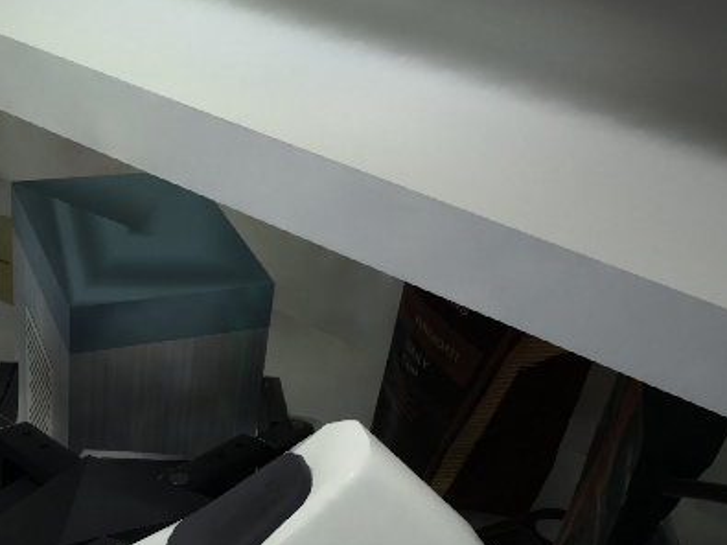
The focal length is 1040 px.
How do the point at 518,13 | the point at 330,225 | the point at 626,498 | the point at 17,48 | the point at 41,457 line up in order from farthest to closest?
the point at 518,13, the point at 41,457, the point at 626,498, the point at 17,48, the point at 330,225

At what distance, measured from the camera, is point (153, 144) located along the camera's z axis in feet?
0.726

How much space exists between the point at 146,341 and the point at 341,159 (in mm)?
159

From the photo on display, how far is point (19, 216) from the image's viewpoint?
36.6 centimetres

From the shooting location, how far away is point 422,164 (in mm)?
204

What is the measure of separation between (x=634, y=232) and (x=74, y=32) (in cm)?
13.6

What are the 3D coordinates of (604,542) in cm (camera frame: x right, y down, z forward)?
(5.9, 6.6, 26.2)

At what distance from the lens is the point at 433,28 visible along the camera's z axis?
284 mm

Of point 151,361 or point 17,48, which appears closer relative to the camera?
point 17,48

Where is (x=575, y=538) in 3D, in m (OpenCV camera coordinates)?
(0.057, 0.072, 0.291)

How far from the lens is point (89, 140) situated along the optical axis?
0.757 ft

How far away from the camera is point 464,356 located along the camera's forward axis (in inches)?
16.62

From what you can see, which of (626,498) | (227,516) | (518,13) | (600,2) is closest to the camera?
(227,516)

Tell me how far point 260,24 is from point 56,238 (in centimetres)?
12.4

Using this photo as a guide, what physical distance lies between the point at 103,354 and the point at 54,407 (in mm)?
40

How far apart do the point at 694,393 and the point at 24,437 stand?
0.187m

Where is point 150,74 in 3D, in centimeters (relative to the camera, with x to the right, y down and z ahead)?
(-4.7, -4.3, 22.4)

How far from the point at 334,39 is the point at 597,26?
0.088 m

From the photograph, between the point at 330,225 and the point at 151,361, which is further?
the point at 151,361

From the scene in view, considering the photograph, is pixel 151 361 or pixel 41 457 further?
pixel 151 361

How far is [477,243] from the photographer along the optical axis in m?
0.191

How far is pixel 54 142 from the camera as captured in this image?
621 millimetres

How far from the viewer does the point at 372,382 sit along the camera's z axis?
0.538 m
